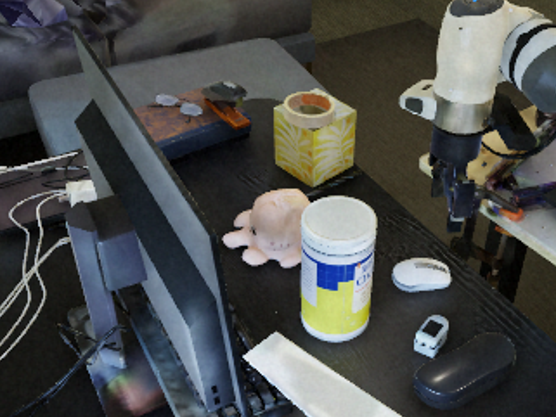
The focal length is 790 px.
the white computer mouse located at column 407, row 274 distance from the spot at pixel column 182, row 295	0.49 meters
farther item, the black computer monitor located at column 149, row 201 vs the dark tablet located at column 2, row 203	the dark tablet
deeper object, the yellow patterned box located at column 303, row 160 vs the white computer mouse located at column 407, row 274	the yellow patterned box
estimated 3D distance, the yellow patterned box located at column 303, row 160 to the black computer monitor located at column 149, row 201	0.52 meters
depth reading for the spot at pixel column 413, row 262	1.31 meters
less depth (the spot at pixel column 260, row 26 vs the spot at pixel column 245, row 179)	the spot at pixel column 245, row 179
